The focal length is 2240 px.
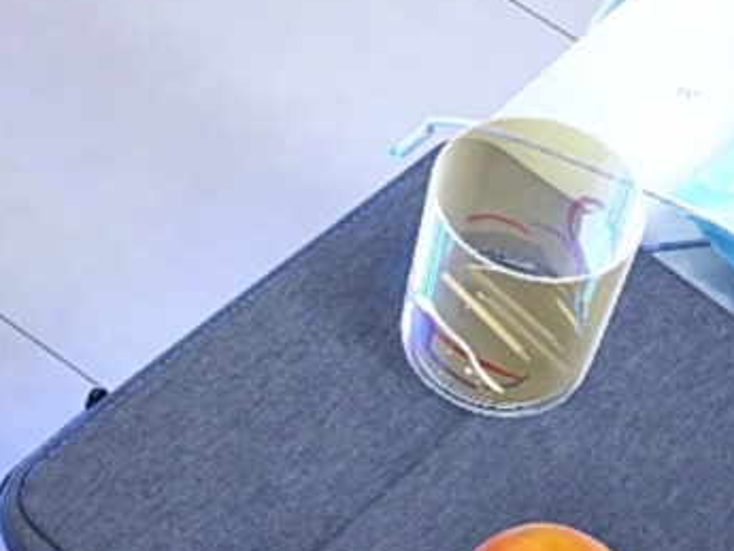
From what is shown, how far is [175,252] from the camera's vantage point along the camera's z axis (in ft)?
6.085

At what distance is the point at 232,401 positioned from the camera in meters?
0.830

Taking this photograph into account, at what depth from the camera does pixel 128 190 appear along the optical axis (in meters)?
1.889

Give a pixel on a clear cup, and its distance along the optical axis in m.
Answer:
(554, 243), 0.871 m

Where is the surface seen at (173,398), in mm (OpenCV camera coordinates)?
(-71, 45, 827)

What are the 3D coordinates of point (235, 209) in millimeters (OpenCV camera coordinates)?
(-111, -55, 1892)

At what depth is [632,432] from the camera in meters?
0.848

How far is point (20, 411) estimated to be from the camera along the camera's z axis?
5.692 feet

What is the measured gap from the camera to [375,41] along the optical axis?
80.33 inches

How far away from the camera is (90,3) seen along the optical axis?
201.9 centimetres

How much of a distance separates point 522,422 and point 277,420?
0.093m

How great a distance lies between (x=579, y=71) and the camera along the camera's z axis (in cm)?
100.0

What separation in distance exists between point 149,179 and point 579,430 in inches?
43.11
